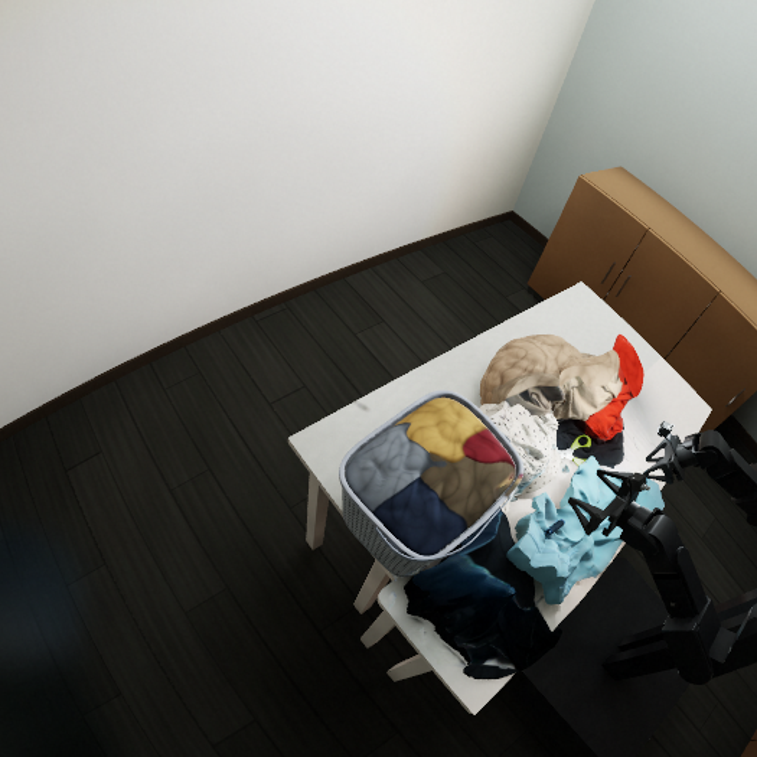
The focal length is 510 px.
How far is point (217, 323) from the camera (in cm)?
220.9
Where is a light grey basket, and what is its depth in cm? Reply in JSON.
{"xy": [352, 509], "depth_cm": 96.8}
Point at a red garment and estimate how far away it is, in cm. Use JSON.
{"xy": [610, 418], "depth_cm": 129.8}
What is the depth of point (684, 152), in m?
2.058
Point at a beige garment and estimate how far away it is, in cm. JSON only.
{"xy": [554, 384], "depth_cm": 123.4}
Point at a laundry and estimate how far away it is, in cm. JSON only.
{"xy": [395, 476], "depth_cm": 91.2}
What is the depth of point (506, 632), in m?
1.004
